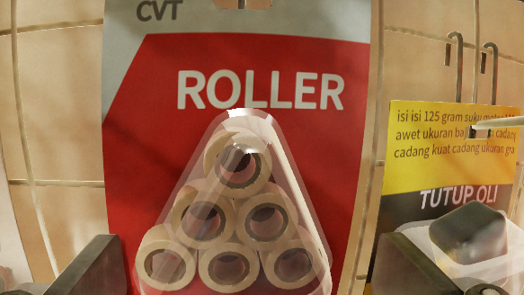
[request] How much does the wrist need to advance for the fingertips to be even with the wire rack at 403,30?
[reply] About 0.5 cm along the axis.
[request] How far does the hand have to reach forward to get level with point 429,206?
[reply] Around 0.6 cm forward.
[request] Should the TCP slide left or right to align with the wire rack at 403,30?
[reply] That's right.
